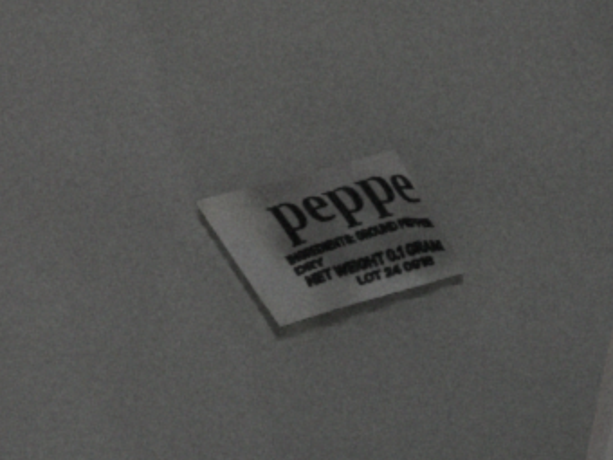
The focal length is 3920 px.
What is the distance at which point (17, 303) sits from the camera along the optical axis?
49.8 centimetres

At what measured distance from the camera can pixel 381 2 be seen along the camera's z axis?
0.55m

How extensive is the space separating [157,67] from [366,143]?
3.1cm

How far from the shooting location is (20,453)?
479mm

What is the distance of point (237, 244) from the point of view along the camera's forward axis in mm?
507

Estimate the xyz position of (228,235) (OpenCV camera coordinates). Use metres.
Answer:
(-0.010, 0.001, 0.508)

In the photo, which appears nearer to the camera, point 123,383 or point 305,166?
point 123,383

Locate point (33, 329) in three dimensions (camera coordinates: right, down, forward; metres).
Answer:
(-0.035, 0.013, 0.495)

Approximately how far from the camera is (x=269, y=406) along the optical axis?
48.9 centimetres

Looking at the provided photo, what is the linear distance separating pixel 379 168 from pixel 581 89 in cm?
3.6

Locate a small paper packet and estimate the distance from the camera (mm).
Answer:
(298,244), 506 mm

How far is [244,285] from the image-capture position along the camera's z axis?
1.653 ft

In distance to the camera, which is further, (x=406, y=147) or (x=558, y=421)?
(x=406, y=147)

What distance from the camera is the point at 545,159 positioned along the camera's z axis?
1.727 ft

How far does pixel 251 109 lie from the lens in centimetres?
52.9

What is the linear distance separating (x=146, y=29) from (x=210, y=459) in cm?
8.0
